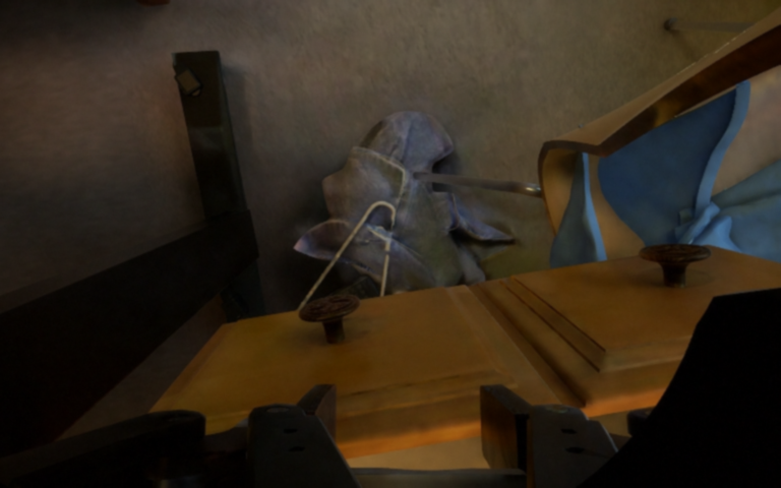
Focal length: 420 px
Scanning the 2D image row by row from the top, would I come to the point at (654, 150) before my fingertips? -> Yes
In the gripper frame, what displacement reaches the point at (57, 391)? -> 9.7 inches left / 1.1 inches down / 6.7 inches forward
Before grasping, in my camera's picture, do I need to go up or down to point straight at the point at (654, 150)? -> Up
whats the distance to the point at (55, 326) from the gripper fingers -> About 12.0 inches
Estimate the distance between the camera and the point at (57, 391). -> About 11.8 inches
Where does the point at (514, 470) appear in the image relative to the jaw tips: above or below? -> Below
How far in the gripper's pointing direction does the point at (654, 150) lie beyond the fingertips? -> About 10.3 inches
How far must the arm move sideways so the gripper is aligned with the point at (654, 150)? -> 10.3 inches right
